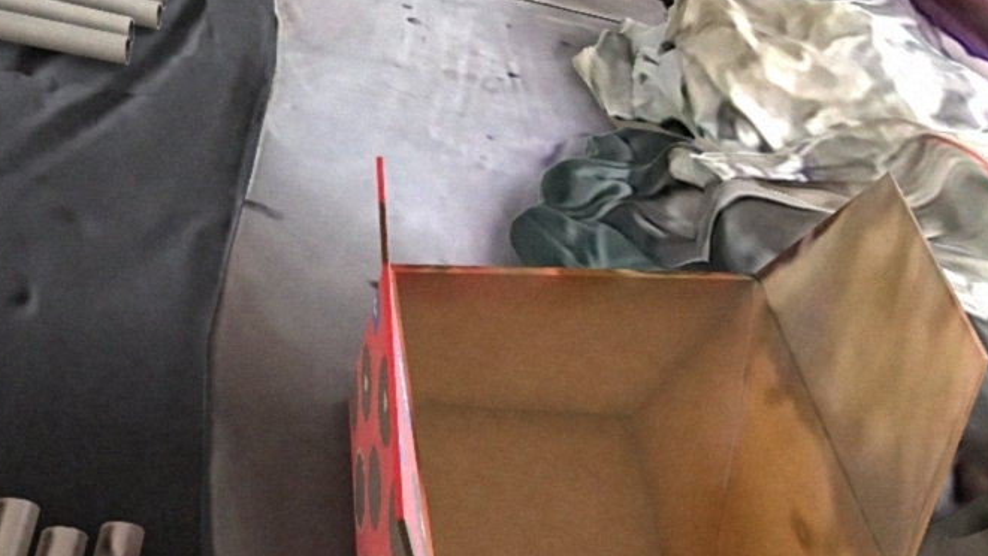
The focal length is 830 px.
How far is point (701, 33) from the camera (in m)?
0.463
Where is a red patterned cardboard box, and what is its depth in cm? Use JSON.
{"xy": [677, 431], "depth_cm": 34.9}
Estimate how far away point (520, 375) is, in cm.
34.3
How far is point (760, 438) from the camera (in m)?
0.297
